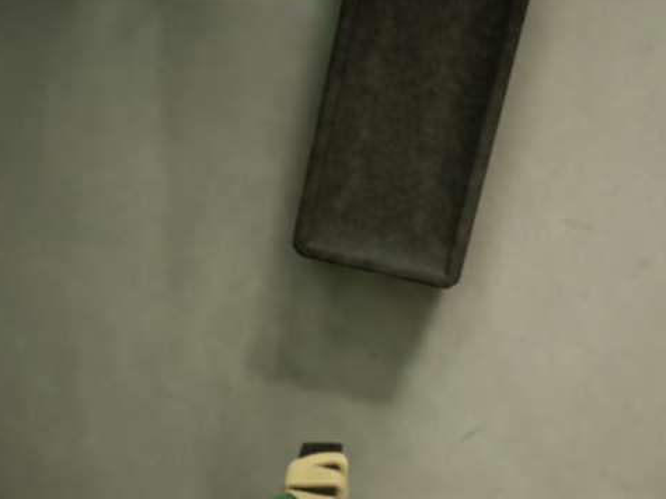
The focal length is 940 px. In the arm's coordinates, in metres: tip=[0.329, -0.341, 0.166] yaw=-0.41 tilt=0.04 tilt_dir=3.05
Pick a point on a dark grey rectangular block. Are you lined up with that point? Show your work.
Dark grey rectangular block: at (401, 220)
Going straight down, the gripper lands at: (496, 292)
Offset right in the image ≈ -0.029 m
Offset up in the image ≈ 0.028 m
Image right, in the arm's axes = (cos(yaw), sin(yaw)) = (cos(-0.41), sin(-0.41)) = (0.917, -0.399)
Image up, in the arm's axes = (-sin(yaw), cos(yaw)) = (0.399, 0.917)
Move = offset right × image right + offset up × image up = -0.029 × (0.917, -0.399) + 0.028 × (0.399, 0.917) = (-0.015, 0.037) m
New position = tip + move = (0.329, -0.341) + (-0.015, 0.037) = (0.314, -0.304) m
Length of the move = √((-0.015)² + 0.037²) = 0.040 m
Lined up (within 0.02 m)? 0.040 ≥ 0.02, so no
